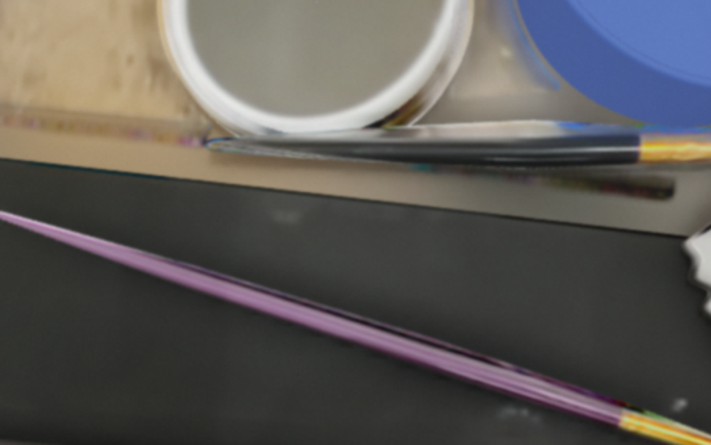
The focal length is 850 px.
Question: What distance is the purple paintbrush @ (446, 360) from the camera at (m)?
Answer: Maybe 0.161m.

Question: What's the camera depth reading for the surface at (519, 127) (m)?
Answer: It's roughly 0.187m from the lens.

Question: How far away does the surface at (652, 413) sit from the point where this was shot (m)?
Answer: It's about 0.161m away.

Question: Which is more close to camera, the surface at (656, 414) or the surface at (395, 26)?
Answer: Closer: the surface at (656, 414)

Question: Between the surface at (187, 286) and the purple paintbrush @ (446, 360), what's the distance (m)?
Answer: Around 0.052m.

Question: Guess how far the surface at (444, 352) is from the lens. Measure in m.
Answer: I'd say 0.162m.

